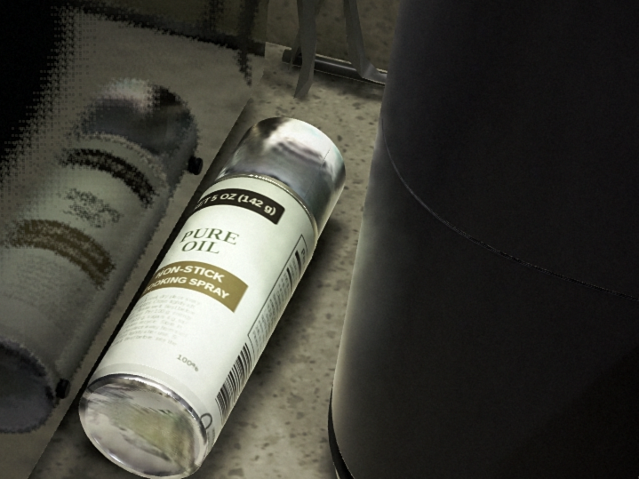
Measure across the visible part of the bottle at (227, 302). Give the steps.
Real size ≈ 5.1 cm
Edge pixels: (161, 262), (273, 330)
Size in pixels = √((273 - 161)² + (330 - 262)²) = 131 px
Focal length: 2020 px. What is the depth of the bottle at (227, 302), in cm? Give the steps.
Depth = focal length · real size / size in pixels = 2020 · 5.1 / 131 = 78.6 cm
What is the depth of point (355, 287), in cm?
71.7
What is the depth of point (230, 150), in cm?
91.1
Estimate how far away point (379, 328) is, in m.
0.689
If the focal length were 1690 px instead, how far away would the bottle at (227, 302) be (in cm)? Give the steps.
Depth = focal length · real size / size in pixels = 1690 · 5.1 / 131 = 65.8 cm
